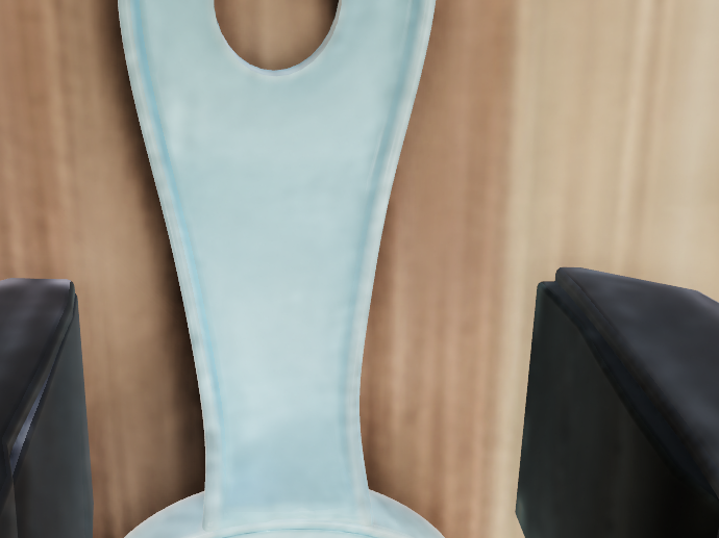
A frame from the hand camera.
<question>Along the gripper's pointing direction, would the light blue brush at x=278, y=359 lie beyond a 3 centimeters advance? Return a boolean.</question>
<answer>false</answer>
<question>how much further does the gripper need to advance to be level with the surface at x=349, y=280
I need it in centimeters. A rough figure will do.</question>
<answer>roughly 2 centimeters</answer>
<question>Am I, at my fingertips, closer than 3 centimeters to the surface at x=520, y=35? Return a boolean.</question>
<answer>false</answer>
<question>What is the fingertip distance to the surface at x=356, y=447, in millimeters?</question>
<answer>roughly 16 millimeters</answer>
